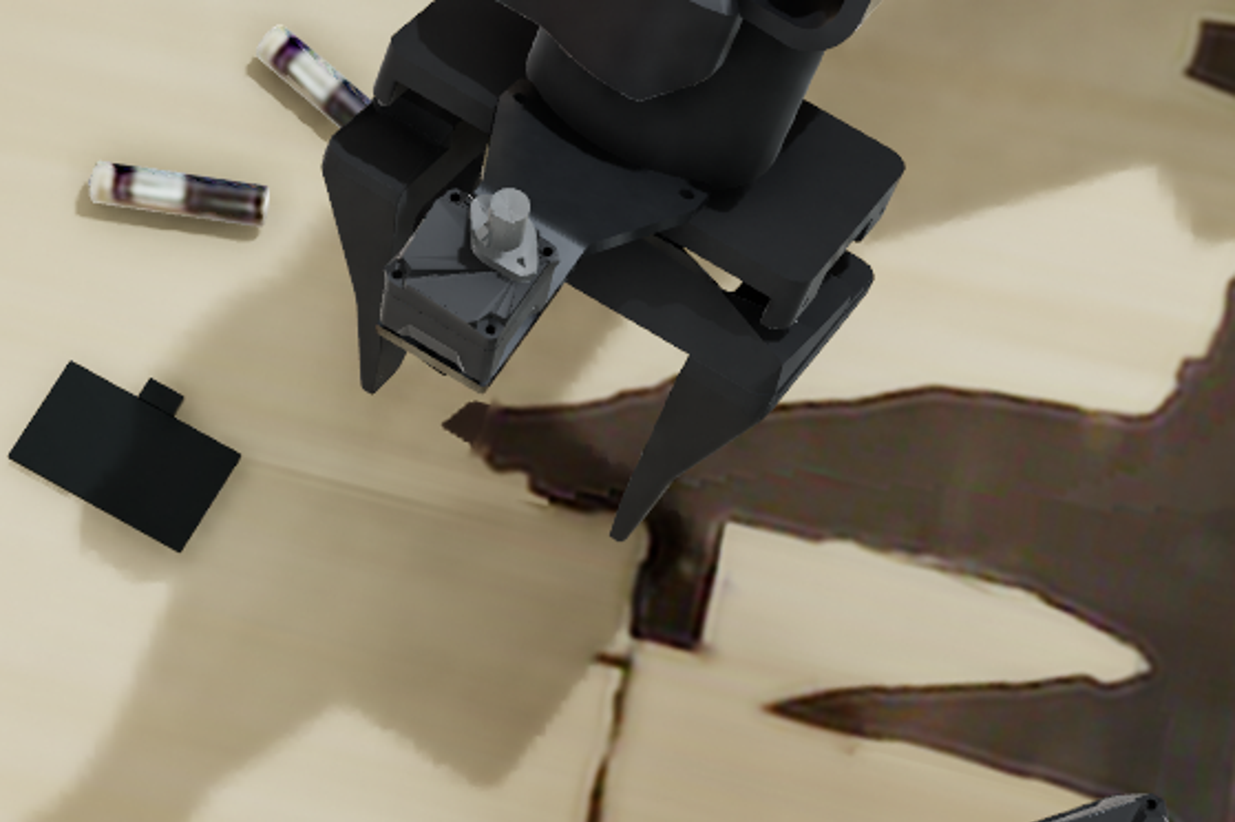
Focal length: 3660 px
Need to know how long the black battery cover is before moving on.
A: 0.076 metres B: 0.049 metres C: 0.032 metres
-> B
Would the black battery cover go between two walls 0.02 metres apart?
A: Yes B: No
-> B
